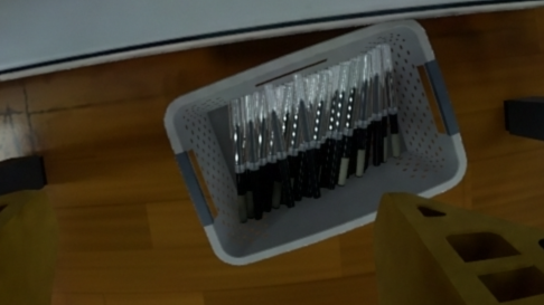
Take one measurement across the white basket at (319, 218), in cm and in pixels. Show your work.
Actual size ≈ 24.9 cm
Edges: (188, 191), (447, 93)
Size in pixels = sqrt((447 - 188)^2 + (191 - 93)^2) = 277 px
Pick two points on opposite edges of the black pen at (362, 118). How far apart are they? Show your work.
Actual size ≈ 13.6 cm
Edges: (361, 177), (365, 53)
Size in pixels = sqrt((365 - 361)^2 + (177 - 53)^2) = 124 px
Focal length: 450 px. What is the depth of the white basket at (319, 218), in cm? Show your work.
Distance from the camera = focal length * actual size / size in pixels = 450 * 24.9 / 277 = 40.5 cm
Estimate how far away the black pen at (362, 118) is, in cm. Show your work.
Distance from the camera = focal length * actual size / size in pixels = 450 * 13.6 / 124 = 49.4 cm
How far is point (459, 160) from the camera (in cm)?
37.3
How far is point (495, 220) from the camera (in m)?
0.068
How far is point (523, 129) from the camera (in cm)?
43.9
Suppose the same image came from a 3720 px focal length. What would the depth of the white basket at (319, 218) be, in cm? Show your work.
Distance from the camera = focal length * actual size / size in pixels = 3720 * 24.9 / 277 = 334.4 cm
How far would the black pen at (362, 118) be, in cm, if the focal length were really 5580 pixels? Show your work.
Distance from the camera = focal length * actual size / size in pixels = 5580 * 13.6 / 124 = 612.0 cm
